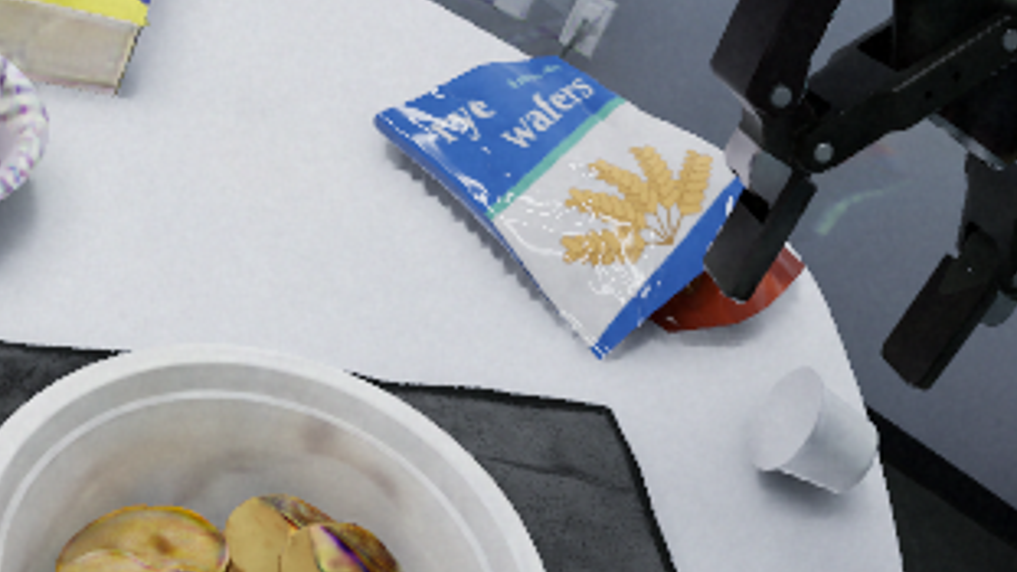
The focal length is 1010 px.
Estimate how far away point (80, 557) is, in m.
0.25
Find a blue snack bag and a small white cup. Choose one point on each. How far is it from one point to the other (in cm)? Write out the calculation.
Blue snack bag: pixel (518, 161), depth ≈ 50.0 cm
Small white cup: pixel (789, 429), depth ≈ 43.1 cm
Gap in the image plane ≈ 17.6 cm
Depth gap = 50.0 - 43.1 = 6.9 cm
Total distance = sqrt(gap in the image plane^2 + depth gap^2) = sqrt(17.6^2 + 6.9^2) = 18.9 cm
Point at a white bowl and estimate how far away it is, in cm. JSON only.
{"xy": [148, 442], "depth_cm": 28.0}
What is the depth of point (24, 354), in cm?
33.1
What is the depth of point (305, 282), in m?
0.42
